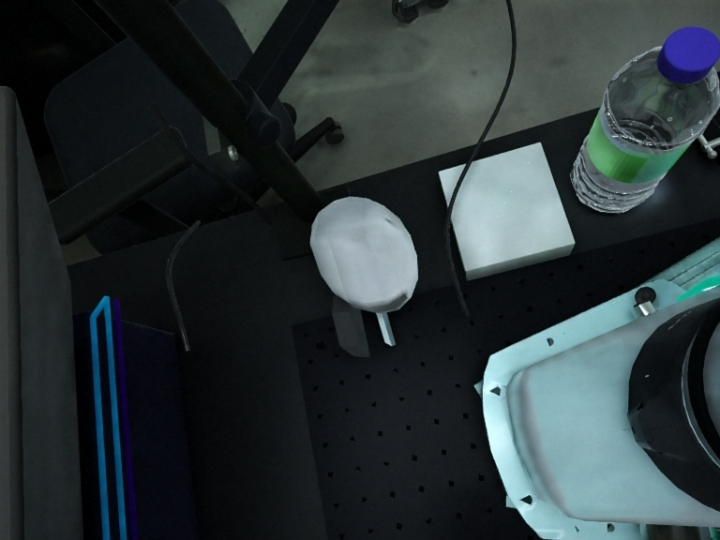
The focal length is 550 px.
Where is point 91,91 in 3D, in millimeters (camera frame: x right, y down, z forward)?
(-562, -374, 1136)

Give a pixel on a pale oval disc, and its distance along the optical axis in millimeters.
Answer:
(367,235), 391 millimeters

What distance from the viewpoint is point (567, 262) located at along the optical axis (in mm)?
485

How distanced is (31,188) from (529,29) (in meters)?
1.487

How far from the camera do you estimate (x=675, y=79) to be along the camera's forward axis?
0.326m

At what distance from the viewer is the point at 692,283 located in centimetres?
43.5

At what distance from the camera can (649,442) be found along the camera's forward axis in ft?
0.949

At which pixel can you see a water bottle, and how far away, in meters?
(669, 79), 0.329 meters

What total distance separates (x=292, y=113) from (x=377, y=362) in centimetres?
81.3

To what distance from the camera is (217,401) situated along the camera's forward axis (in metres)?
0.534

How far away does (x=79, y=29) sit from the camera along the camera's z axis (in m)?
1.138

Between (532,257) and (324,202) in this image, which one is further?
(324,202)

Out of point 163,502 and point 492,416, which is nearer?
point 492,416

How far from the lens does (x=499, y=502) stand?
0.451m

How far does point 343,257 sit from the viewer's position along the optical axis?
394mm

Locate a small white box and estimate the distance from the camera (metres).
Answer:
[508,232], 0.475 metres

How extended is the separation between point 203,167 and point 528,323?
0.993 ft

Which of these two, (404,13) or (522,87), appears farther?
(404,13)

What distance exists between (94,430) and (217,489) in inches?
5.91

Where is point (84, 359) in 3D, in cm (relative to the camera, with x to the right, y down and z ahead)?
(-21.6, 7.0, 42.5)
